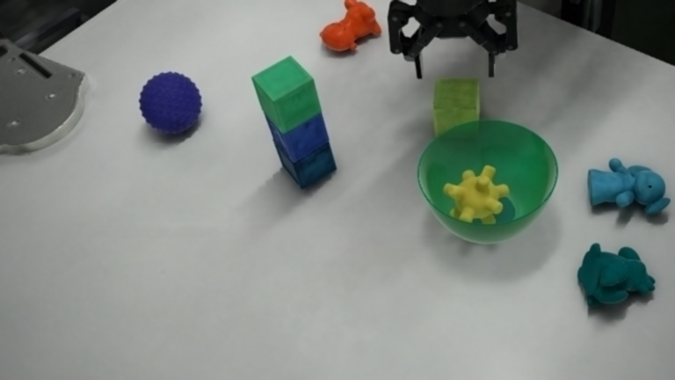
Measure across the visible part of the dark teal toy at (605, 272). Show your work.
Physical span ≈ 6.6 cm
Edges: (578, 281), (641, 262)
Apparent span = √((641 − 578)² + (281 − 262)²) = 66 px
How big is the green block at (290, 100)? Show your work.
Physical span ≈ 7.5 cm
Edges: (271, 65), (303, 122)
Apparent span = √((303 − 271)² + (122 − 65)²) = 65 px
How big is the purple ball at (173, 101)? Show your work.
Physical span ≈ 8.4 cm
Edges: (139, 106), (201, 98)
Apparent span = √((201 − 139)² + (106 − 98)²) = 63 px
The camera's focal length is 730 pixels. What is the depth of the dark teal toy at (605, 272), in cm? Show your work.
Distance from the camera = focal length × physical span ÷ apparent span = 730 × 6.6 ÷ 66 = 73.0 cm
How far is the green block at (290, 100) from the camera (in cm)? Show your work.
Distance from the camera = focal length × physical span ÷ apparent span = 730 × 7.5 ÷ 65 = 84.2 cm
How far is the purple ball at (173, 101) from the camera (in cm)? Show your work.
Distance from the camera = focal length × physical span ÷ apparent span = 730 × 8.4 ÷ 63 = 97.3 cm
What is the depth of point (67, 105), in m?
1.097
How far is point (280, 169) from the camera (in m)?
0.969
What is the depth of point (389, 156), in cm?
95.0
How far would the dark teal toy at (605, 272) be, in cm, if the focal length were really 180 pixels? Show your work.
Distance from the camera = focal length × physical span ÷ apparent span = 180 × 6.6 ÷ 66 = 18.0 cm
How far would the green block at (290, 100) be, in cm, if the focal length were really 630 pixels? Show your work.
Distance from the camera = focal length × physical span ÷ apparent span = 630 × 7.5 ÷ 65 = 72.7 cm
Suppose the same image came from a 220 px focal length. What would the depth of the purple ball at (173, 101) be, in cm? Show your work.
Distance from the camera = focal length × physical span ÷ apparent span = 220 × 8.4 ÷ 63 = 29.3 cm
